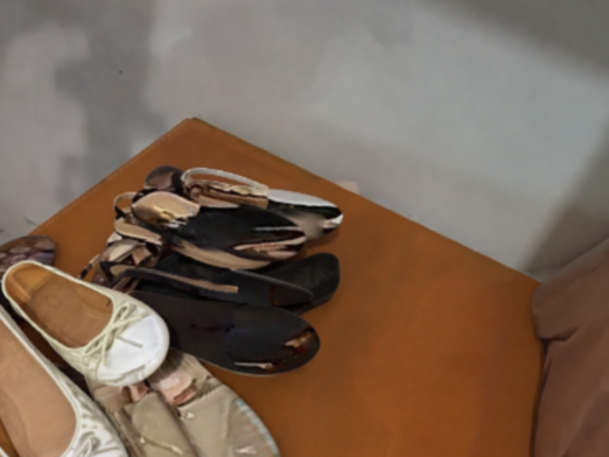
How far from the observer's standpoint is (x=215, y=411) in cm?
55.8

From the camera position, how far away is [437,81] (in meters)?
0.719

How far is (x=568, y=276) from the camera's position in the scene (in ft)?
2.431

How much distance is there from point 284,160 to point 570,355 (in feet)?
1.771

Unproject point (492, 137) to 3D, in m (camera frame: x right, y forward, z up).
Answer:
(0.260, 0.732, 0.126)

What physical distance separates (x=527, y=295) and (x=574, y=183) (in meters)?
0.194

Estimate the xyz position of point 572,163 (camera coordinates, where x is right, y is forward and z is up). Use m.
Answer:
(0.358, 0.703, 0.087)

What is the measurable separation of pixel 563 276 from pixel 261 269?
0.436m

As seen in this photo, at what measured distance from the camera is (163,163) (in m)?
0.869

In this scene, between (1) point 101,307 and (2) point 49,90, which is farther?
(2) point 49,90

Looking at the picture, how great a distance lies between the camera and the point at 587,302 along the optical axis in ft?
2.145

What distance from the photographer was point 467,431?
643mm

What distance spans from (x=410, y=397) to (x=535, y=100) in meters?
0.412

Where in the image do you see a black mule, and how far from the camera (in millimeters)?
[271,338], 582 millimeters

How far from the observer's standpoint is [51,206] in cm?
141.8

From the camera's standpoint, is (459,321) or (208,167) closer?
(459,321)

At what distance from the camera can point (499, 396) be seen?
685mm

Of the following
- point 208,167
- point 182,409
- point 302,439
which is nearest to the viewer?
point 182,409
